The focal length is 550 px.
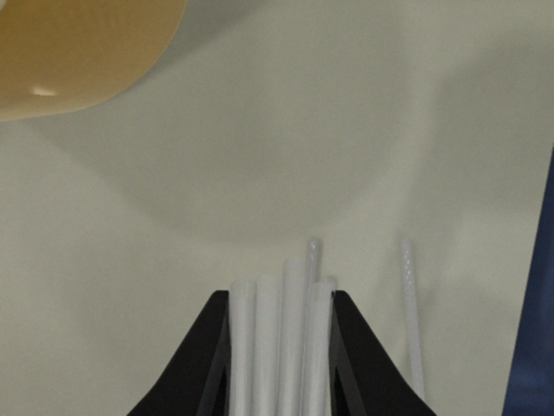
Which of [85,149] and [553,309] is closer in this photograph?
[85,149]

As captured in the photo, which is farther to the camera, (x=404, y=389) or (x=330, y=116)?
(x=330, y=116)

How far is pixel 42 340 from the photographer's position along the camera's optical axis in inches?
11.10

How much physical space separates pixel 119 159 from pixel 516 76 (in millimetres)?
188

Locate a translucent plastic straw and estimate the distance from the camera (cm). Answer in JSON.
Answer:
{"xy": [415, 337], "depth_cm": 27.2}

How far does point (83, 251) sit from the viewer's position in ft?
0.888

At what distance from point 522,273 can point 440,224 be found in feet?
0.160

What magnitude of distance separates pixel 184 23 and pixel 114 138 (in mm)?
62

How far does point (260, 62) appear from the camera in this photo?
0.818 ft

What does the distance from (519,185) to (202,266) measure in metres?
0.158

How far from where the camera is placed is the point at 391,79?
0.250 metres

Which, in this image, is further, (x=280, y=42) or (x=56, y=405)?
(x=56, y=405)

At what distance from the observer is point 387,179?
261mm

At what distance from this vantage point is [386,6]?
0.798ft

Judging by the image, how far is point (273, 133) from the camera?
0.842ft

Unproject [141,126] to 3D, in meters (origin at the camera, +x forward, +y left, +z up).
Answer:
(0.257, 0.064, 0.038)

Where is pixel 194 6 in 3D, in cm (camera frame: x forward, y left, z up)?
(24.4, 3.7, 9.0)

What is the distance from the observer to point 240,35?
0.810 feet
